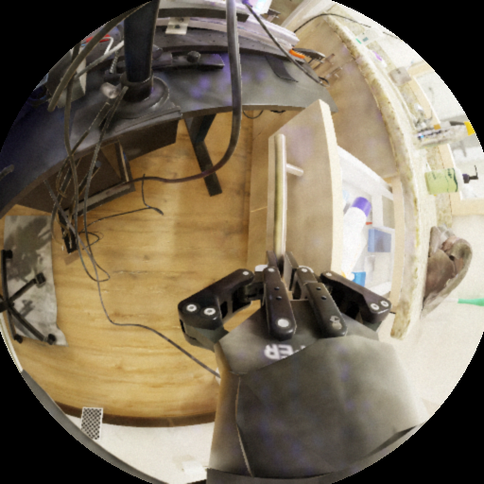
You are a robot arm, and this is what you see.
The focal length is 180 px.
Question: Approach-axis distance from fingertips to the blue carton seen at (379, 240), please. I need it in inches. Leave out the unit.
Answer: 5.8

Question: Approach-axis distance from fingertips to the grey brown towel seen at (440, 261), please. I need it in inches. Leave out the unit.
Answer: 1.8

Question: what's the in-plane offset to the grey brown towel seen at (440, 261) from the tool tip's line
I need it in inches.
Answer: 15.5 right; 1.4 down

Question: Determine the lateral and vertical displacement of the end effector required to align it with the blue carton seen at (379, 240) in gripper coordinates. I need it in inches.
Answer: 10.1 right; 1.1 down

